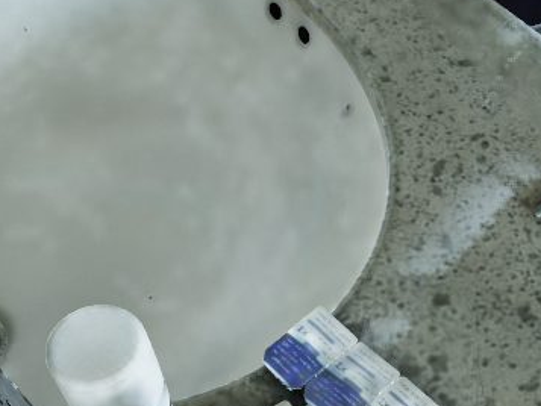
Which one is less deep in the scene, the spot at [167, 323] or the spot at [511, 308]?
spot at [511, 308]
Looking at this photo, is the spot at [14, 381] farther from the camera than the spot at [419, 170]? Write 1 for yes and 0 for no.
1
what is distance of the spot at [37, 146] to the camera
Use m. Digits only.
0.711
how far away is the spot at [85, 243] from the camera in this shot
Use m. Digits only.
0.669
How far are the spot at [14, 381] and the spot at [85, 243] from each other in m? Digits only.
0.112
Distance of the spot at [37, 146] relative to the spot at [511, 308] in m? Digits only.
0.406
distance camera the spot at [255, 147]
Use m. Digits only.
0.672
